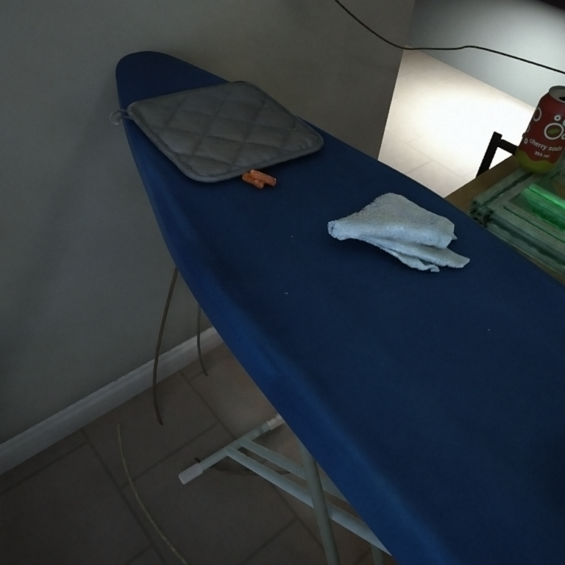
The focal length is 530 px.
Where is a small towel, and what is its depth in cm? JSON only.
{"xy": [390, 230], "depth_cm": 56.8}
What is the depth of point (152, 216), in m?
1.126
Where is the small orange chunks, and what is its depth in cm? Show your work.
Location: (253, 174)
Endpoints: (244, 173), (273, 185)
Apparent span = √((273 - 244)² + (185 - 173)²) = 31 px
Real span ≈ 3.9 cm
Depth = focal length × real span / apparent span = 530 × 3.9 / 31 = 66.7 cm
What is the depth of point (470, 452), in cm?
43.5
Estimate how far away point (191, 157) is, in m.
0.666
